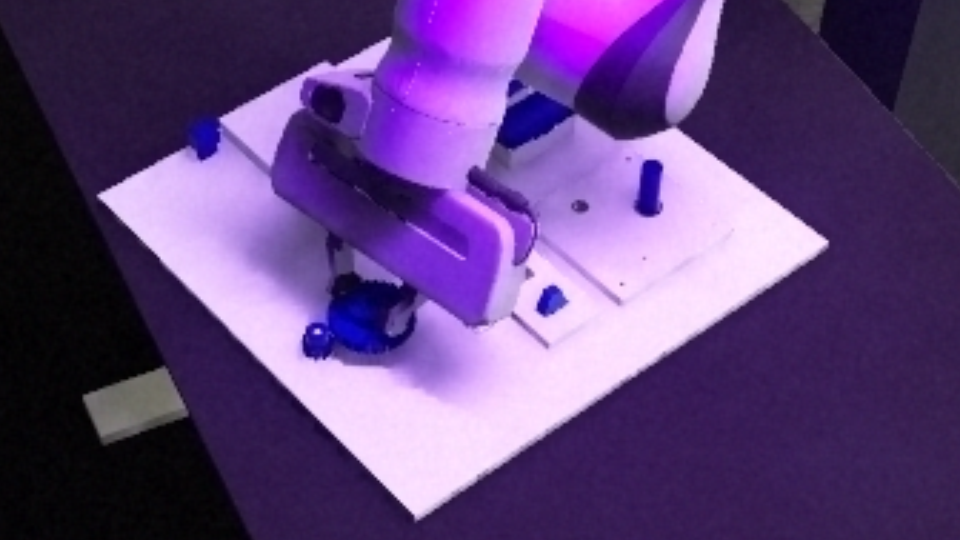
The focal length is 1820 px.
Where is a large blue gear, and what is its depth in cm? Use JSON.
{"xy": [364, 307], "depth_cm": 125.4}
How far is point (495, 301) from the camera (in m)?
1.167
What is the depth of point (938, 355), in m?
1.253
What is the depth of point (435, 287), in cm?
118.8
